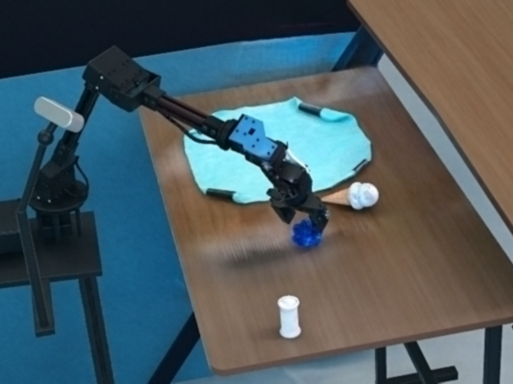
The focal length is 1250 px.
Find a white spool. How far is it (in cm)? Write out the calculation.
Location: (288, 305)
Opposite edges: (288, 296), (290, 337)
Span in pixels = √((290 − 288)² + (337 − 296)²) = 41 px
Actual span ≈ 5.8 cm
Depth = focal length × actual span ÷ span in pixels = 1250 × 5.8 ÷ 41 = 176.8 cm
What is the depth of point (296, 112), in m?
2.272
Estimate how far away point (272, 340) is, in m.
1.741
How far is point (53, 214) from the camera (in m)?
2.021
